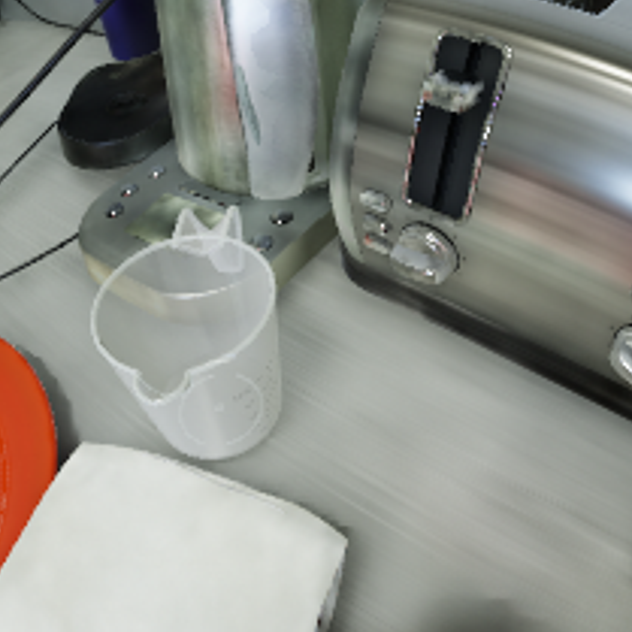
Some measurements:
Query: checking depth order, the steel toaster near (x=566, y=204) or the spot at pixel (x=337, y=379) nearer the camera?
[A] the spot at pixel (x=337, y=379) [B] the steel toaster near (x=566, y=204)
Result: B
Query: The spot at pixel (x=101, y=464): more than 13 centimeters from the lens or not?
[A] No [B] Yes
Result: B
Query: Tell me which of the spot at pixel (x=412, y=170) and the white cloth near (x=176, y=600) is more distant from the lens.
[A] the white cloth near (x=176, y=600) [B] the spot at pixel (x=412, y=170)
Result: B
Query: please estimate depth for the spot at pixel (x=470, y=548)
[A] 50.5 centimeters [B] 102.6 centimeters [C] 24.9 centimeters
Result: C
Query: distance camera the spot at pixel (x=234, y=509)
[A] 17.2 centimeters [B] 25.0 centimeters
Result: B
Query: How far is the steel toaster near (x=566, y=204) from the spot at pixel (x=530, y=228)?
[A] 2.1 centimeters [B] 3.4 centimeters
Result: A
